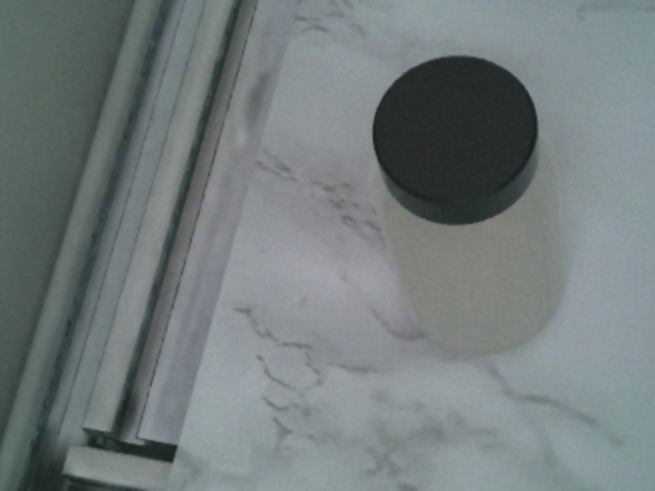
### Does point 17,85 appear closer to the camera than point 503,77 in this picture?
No

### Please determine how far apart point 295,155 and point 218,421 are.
0.090 meters

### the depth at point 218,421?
0.555 meters

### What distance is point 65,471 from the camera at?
0.574 meters

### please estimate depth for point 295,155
0.585 meters

